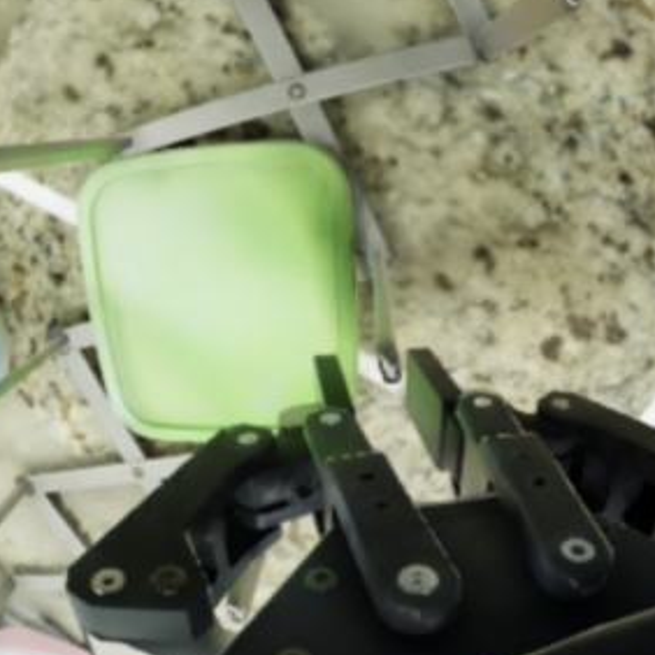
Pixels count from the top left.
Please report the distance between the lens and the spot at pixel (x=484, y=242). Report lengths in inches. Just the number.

8.0

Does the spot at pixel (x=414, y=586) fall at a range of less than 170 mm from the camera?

yes

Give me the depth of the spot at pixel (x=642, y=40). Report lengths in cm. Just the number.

17.3

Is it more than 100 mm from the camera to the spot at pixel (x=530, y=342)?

yes

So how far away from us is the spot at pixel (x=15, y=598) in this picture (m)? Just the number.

0.291

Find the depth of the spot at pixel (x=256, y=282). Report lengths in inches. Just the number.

7.9

